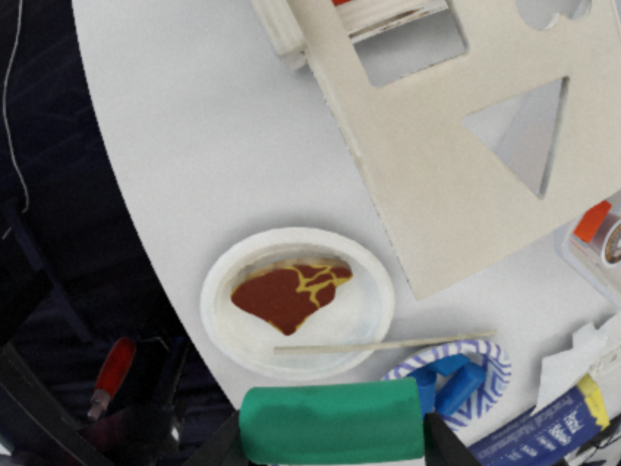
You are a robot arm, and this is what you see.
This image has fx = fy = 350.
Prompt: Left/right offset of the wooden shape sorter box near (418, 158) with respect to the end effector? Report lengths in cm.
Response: right by 2.8 cm

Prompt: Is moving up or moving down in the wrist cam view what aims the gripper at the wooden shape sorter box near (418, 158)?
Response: up

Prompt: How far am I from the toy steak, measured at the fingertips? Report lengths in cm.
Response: approx. 14.9 cm

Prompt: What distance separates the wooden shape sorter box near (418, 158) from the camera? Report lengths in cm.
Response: approx. 11.0 cm

